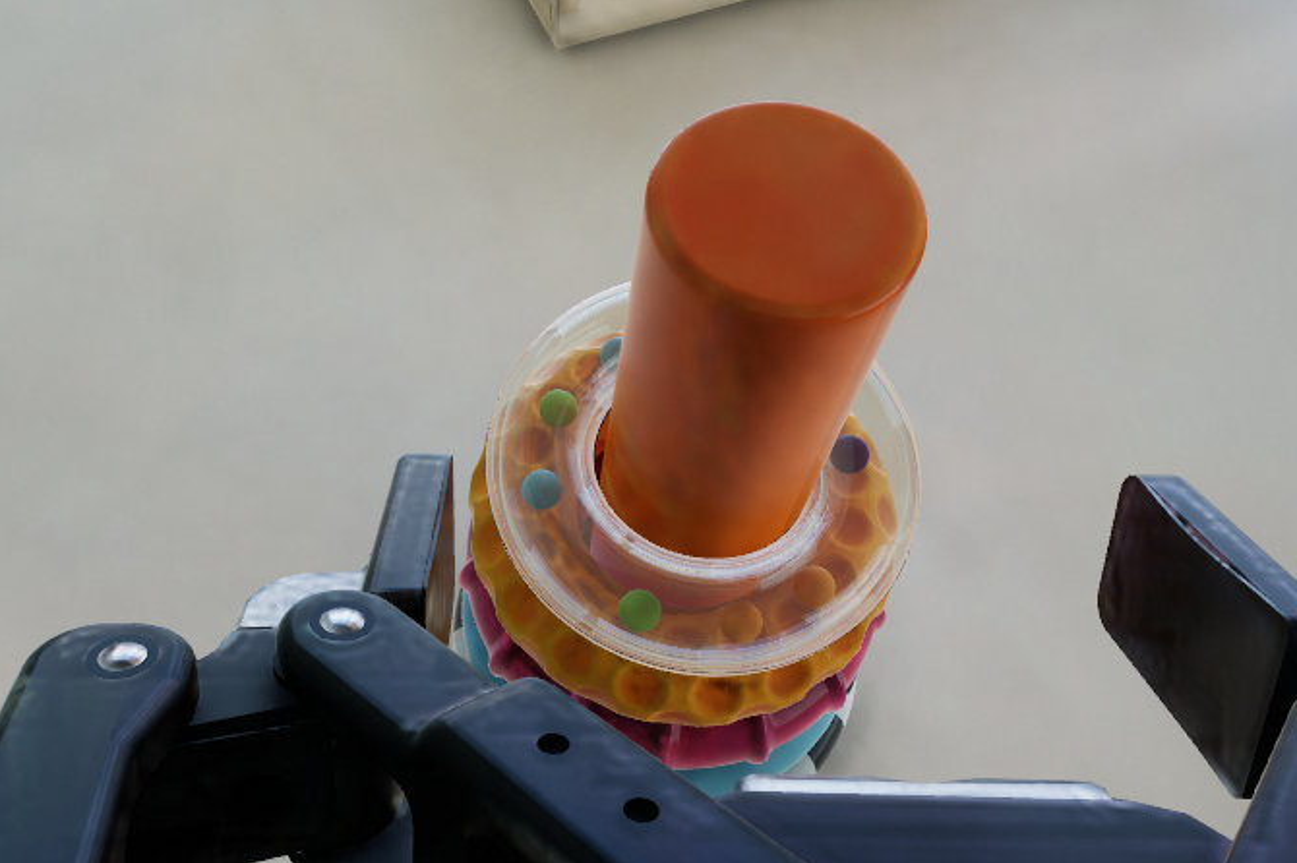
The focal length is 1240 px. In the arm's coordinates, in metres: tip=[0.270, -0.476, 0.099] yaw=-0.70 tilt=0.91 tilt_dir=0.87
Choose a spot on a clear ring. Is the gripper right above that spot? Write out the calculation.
Clear ring: at (554, 428)
Going straight down, the gripper lands at: (716, 607)
Offset right in the image ≈ -0.029 m
Offset up in the image ≈ 0.034 m
Image right, in the arm's axes = (cos(yaw), sin(yaw)) = (cos(-0.70), sin(-0.70)) = (0.765, -0.644)
Image up, in the arm's axes = (-sin(yaw), cos(yaw)) = (0.644, 0.765)
Move = offset right × image right + offset up × image up = -0.029 × (0.765, -0.644) + 0.034 × (0.644, 0.765) = (0.000, 0.045) m
New position = tip + move = (0.270, -0.476) + (0.000, 0.045) = (0.270, -0.431) m
Length of the move = √(0.000² + 0.045²) = 0.045 m
Lined up (within 0.02 m)? 0.045 ≥ 0.02, so no
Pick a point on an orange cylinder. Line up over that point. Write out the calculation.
Orange cylinder: at (734, 358)
Going straight down, the gripper lands at: (716, 607)
Offset right in the image ≈ -0.005 m
Offset up in the image ≈ 0.015 m
Image right, in the arm's axes = (cos(yaw), sin(yaw)) = (cos(-0.70), sin(-0.70)) = (0.765, -0.644)
Image up, in the arm's axes = (-sin(yaw), cos(yaw)) = (0.644, 0.765)
Move = offset right × image right + offset up × image up = -0.005 × (0.765, -0.644) + 0.015 × (0.644, 0.765) = (0.006, 0.015) m
New position = tip + move = (0.270, -0.476) + (0.006, 0.015) = (0.276, -0.461) m
Length of the move = √(0.006² + 0.015²) = 0.016 m
Already lined up (within 0.02 m)? 0.016 < 0.02, so yes
